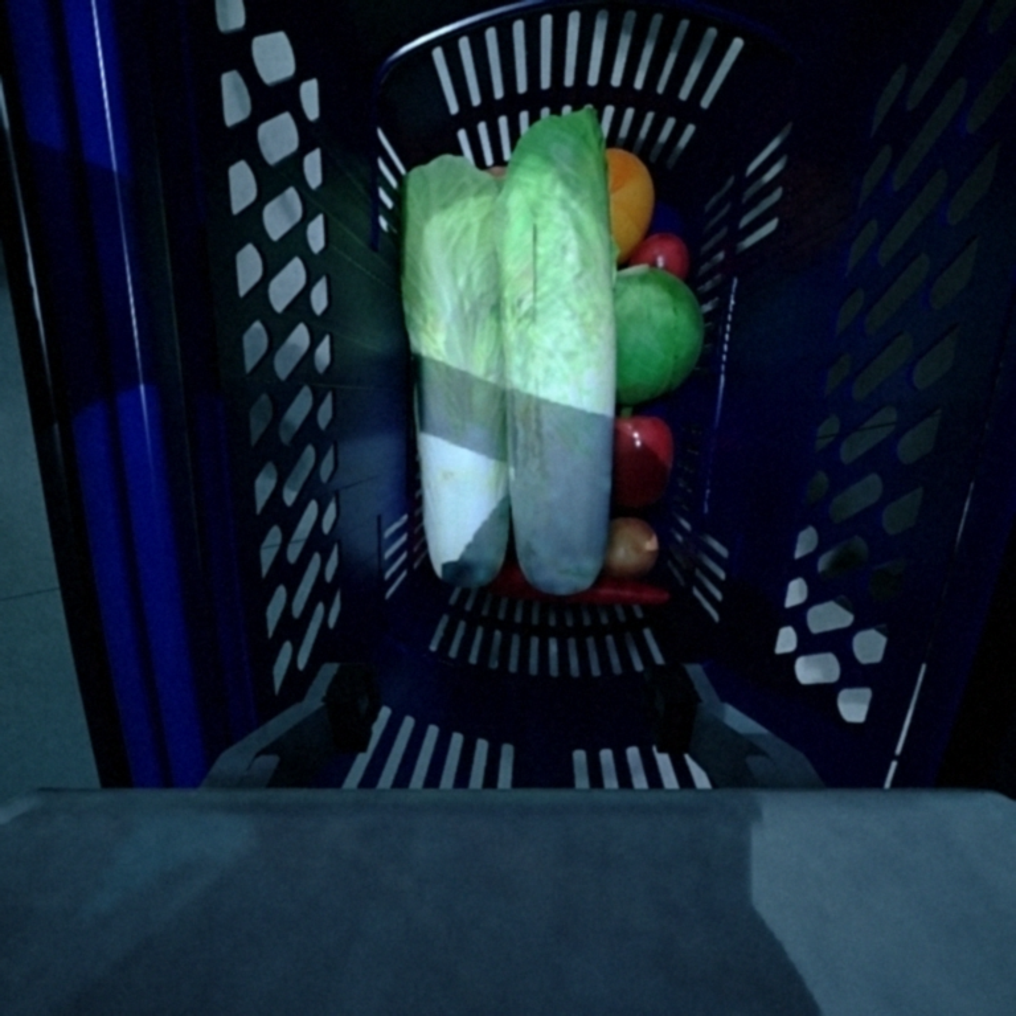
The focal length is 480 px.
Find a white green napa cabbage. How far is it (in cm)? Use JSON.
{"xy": [461, 332], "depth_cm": 32.0}
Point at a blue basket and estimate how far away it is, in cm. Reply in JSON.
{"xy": [159, 660], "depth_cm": 16.5}
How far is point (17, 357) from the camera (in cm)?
50.3
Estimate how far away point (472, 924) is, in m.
0.07
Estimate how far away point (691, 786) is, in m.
0.25
